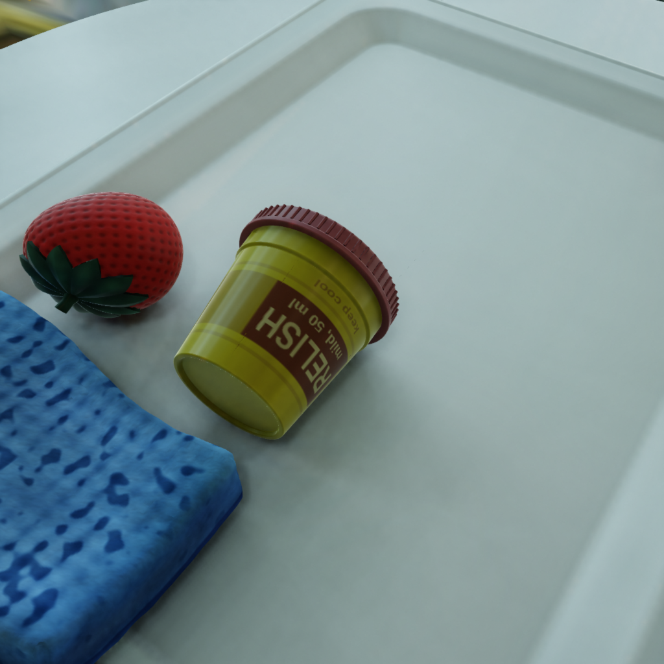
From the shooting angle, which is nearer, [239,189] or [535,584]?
[535,584]

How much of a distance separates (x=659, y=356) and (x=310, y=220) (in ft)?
0.406

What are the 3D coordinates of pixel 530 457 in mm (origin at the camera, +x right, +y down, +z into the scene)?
(57, 36, 222)

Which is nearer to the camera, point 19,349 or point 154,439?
point 154,439

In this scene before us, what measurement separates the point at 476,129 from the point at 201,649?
0.774 ft

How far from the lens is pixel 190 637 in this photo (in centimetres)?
18.6

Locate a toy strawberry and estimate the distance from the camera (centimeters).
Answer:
(87,250), 21.8 centimeters

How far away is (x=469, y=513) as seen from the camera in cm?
21.0

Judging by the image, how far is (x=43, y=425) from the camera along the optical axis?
198mm

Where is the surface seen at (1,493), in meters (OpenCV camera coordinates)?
(-0.078, 0.038, 0.182)

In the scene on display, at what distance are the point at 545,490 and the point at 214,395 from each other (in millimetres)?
96

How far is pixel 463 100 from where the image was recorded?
1.125ft

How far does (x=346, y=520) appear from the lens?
20.7 cm

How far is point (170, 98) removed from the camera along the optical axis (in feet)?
1.055

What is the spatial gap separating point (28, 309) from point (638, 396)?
18.4 centimetres

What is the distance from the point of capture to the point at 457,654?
185 mm

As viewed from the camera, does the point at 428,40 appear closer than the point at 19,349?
No

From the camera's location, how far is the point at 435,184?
30.3 cm
